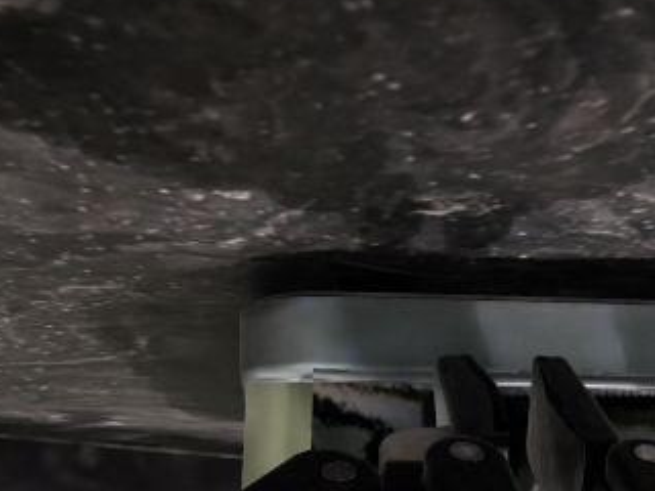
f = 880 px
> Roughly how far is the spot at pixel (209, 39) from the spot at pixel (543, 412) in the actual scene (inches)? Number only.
3.5
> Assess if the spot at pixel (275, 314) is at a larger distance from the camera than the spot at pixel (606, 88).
Yep.
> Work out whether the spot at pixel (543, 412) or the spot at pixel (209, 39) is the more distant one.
spot at pixel (543, 412)
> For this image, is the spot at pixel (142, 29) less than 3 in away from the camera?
Nope.
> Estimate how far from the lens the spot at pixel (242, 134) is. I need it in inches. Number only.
5.6
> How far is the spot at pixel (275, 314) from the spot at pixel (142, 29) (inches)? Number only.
3.7
